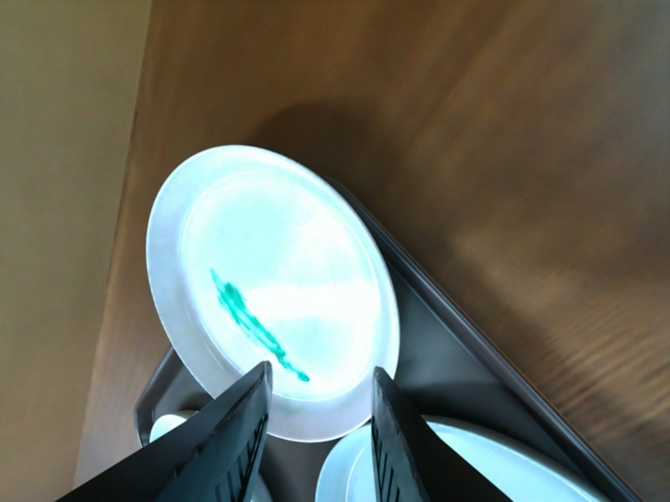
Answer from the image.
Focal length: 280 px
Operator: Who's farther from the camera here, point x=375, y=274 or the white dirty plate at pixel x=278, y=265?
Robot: The white dirty plate at pixel x=278, y=265 is further away.
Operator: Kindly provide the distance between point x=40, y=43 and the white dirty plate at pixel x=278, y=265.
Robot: The distance is about 236 mm.
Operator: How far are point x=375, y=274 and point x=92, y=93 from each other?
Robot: Somewhere around 283 mm.
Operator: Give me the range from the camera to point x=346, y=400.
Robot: Estimated at 171 mm.
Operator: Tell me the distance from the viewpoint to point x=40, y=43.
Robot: Estimated at 197 mm.
